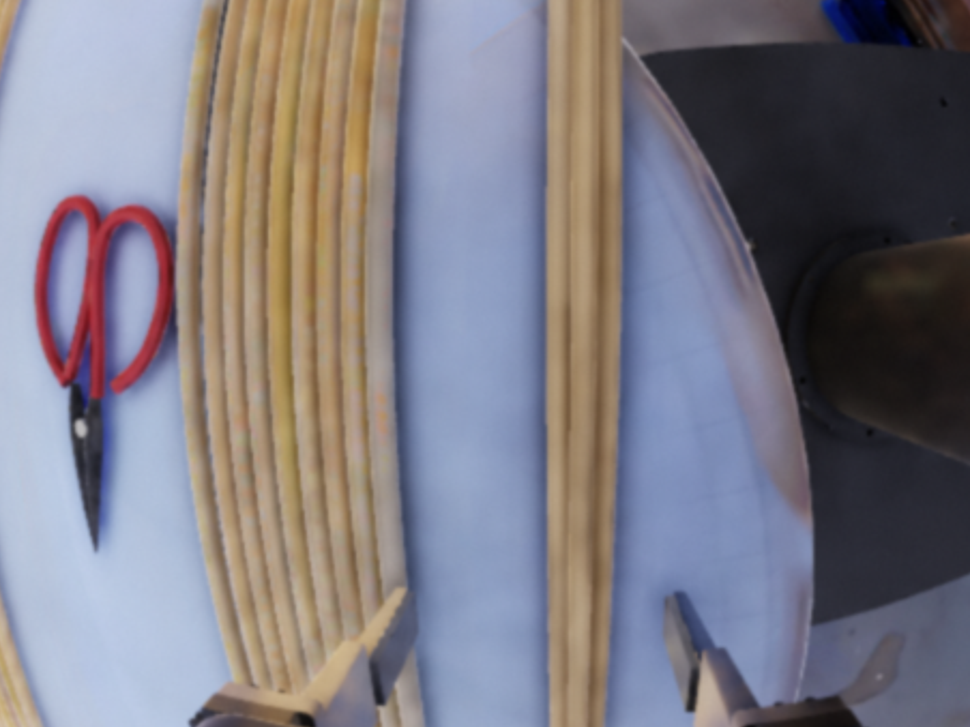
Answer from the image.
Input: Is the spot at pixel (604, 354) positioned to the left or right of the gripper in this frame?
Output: Right
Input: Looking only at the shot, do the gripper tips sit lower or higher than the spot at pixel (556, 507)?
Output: Lower
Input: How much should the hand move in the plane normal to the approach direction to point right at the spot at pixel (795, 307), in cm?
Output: Right 21.0 cm, then up 11.3 cm
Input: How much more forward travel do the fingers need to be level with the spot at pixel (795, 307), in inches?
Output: 11.9 in
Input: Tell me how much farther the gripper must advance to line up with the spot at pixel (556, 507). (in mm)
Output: 6 mm
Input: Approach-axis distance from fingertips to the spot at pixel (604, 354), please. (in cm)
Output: 0.6 cm
